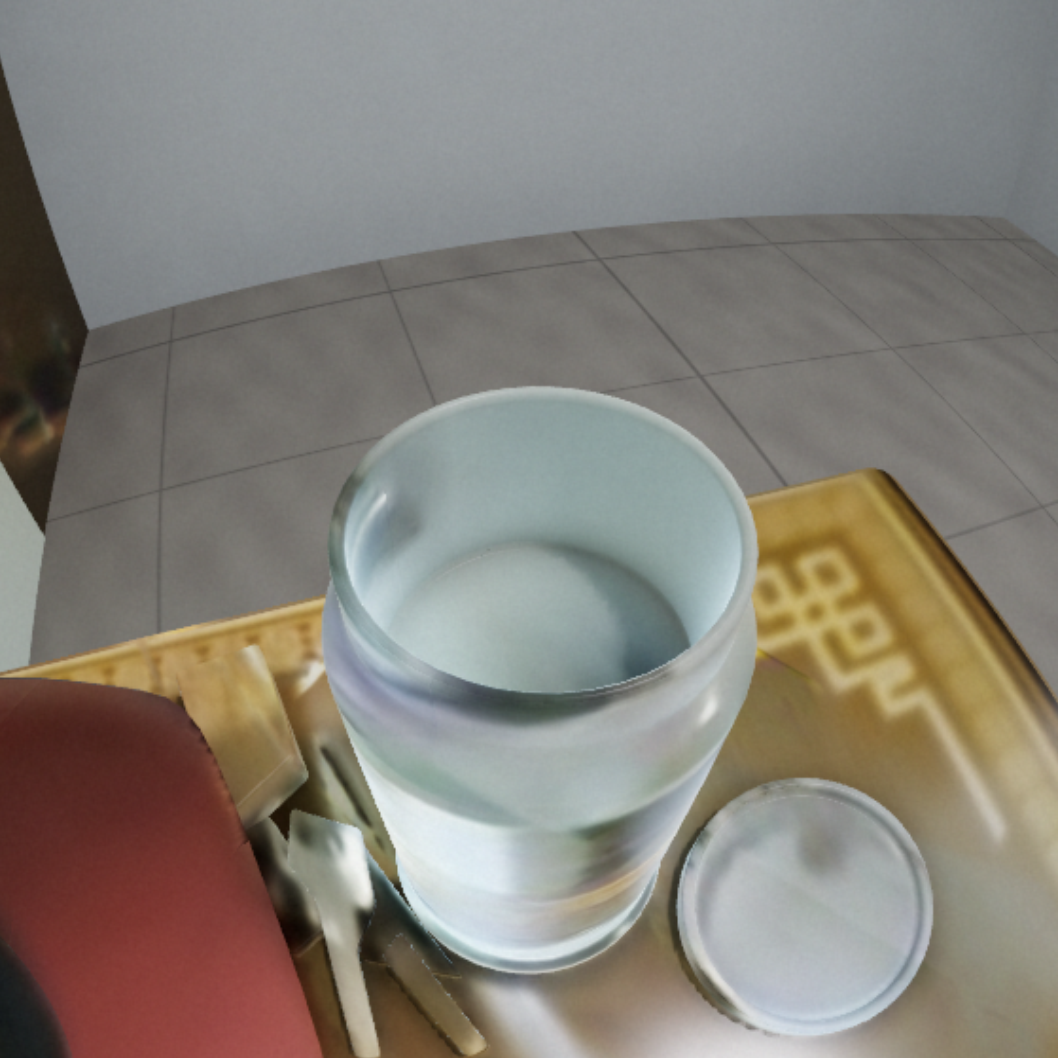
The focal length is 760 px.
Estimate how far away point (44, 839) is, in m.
0.168
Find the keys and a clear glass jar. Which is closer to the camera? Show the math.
Keys: pixel (352, 901), depth ≈ 22.9 cm
Clear glass jar: pixel (525, 574), depth ≈ 17.5 cm
Depths: 17.5 < 22.9
Closer to the camera: clear glass jar
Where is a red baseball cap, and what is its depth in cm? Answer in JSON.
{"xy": [103, 947], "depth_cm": 17.9}
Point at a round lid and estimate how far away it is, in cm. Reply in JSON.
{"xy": [812, 947], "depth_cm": 21.6}
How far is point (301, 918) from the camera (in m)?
0.228
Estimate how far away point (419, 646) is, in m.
0.163
